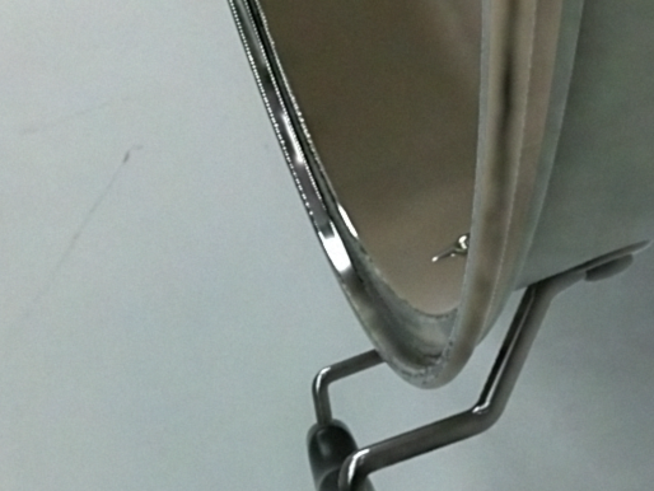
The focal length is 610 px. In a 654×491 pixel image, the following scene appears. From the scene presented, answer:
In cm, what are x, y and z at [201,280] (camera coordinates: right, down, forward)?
(-5.5, 1.8, 26.5)

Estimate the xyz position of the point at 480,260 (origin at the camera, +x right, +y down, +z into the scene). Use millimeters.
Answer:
(12, 2, 51)

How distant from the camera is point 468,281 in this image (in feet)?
0.182

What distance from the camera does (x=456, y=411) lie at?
0.220 metres

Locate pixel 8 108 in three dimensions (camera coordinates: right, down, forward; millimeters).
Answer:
(-171, -68, 339)

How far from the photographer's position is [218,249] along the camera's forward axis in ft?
0.894

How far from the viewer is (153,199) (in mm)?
293

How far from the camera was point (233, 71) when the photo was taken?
1.087 feet

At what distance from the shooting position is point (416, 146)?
0.202 m

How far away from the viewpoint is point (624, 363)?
0.224 metres

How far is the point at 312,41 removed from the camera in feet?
0.729

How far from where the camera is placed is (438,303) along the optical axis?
124 mm
